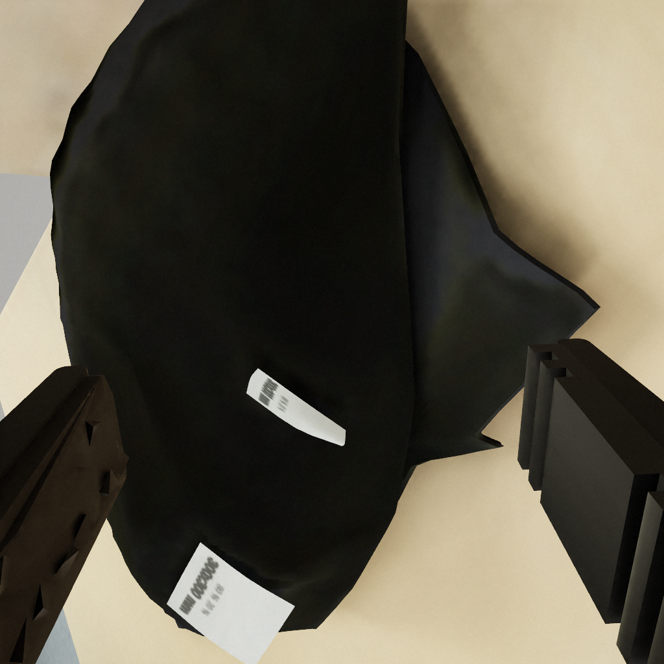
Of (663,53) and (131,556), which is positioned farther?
(131,556)

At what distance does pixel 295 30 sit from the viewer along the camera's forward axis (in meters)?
0.187

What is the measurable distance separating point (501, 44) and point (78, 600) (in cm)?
54.1

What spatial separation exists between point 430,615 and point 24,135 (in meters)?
0.516

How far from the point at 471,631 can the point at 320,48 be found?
228mm

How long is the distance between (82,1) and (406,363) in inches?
15.94

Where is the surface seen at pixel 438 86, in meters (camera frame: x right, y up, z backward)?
(0.040, 0.093, -0.216)

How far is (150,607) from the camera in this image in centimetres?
41.9

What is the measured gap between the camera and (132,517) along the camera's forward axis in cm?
20.8

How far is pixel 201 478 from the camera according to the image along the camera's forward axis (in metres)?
0.203

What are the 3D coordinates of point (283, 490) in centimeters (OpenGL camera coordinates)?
(-1.7, -5.6, -20.2)

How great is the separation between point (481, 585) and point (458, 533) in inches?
0.84

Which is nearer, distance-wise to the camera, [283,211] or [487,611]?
[283,211]

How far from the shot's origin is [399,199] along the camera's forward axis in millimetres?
186

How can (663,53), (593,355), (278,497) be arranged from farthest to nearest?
(278,497) > (663,53) > (593,355)

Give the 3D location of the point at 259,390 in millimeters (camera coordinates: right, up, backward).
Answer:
(-25, -20, -196)

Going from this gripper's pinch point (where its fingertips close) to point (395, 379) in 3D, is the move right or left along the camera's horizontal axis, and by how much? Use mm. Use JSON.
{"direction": "right", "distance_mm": 22}

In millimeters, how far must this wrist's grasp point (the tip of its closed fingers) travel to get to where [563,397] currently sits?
27

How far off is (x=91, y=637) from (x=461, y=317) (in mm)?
484

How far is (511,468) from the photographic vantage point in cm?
21.4

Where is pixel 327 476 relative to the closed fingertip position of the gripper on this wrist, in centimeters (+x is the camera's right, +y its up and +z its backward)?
(-0.1, -4.1, -13.4)

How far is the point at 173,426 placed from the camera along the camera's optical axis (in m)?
0.210

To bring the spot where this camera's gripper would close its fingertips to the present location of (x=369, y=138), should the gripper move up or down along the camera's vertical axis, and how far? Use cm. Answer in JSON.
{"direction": "up", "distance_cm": 7.2}

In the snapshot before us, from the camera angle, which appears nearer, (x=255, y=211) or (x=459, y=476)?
(x=255, y=211)

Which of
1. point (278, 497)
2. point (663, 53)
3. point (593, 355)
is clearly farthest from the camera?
point (278, 497)

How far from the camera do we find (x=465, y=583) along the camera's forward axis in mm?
234

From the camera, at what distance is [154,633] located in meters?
0.420
